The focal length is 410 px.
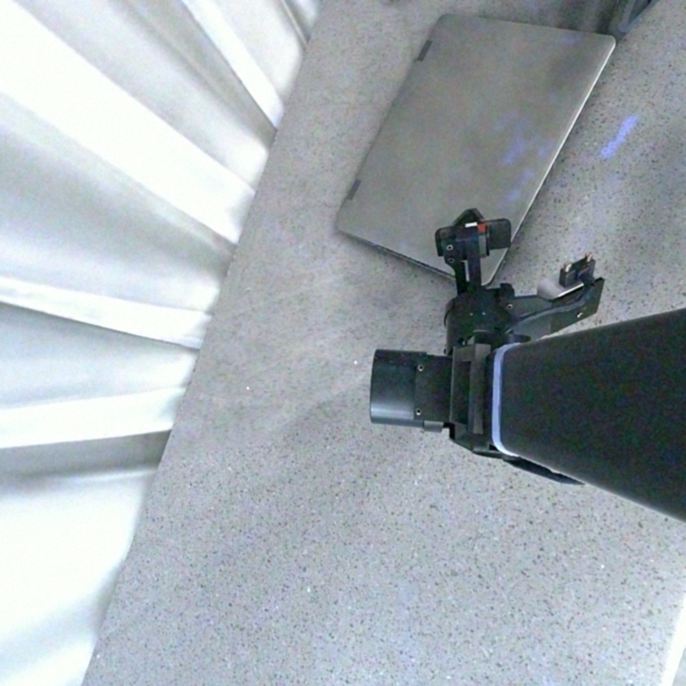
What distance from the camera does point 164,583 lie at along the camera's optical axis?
0.568 metres

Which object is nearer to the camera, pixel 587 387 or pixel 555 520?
pixel 587 387

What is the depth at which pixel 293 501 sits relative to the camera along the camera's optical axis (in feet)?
1.717

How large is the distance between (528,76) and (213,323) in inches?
19.79

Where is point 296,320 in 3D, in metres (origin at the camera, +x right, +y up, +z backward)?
(-0.063, 0.031, -0.553)

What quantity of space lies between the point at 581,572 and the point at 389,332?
321 mm

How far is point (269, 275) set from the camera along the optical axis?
0.574m

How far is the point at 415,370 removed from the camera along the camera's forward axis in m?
0.308

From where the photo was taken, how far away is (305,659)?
0.495 metres

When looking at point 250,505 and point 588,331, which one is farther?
point 250,505

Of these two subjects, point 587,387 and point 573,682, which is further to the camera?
point 573,682

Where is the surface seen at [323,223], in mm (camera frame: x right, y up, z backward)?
(-26, 162, -557)

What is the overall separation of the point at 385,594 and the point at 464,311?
1.136 ft

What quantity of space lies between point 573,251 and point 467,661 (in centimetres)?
46.0

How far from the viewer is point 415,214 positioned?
0.493m

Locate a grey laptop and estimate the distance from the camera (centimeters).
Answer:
(511, 79), 47.6 centimeters

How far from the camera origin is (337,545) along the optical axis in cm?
49.9

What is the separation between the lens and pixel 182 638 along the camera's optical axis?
55.0cm
